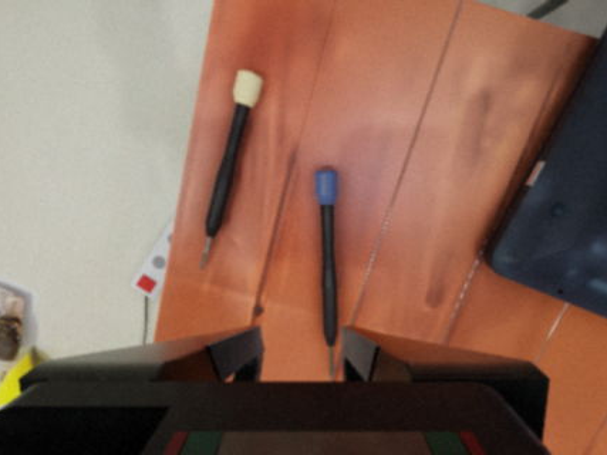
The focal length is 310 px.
What depth does the camera see the small black handled screwdriver seen at (327,201) at?
A. 14.3 inches B. 9.7 inches C. 4.4 inches D. 6.5 inches
D

Please tell me the depth of the dark flat rectangular panel seen at (569,104) as seen from the camera.
A. 5.9 inches B. 11.4 inches
A

depth of the surface at (22,423)
A. 1.6 inches B. 2.7 inches
A

Could you figure out which of the surface at (233,366) and the surface at (603,83) is farther away?
A. the surface at (233,366) B. the surface at (603,83)
B

Would the surface at (149,279) be more than 50 inches from the camera in this shot?
A. No B. Yes
A

Please report the distance between the lens and the surface at (218,199).
A. 3.1 inches B. 6.7 inches C. 14.3 inches
B

please estimate depth for the surface at (569,258)
A. 3.0 inches B. 6.1 inches
B

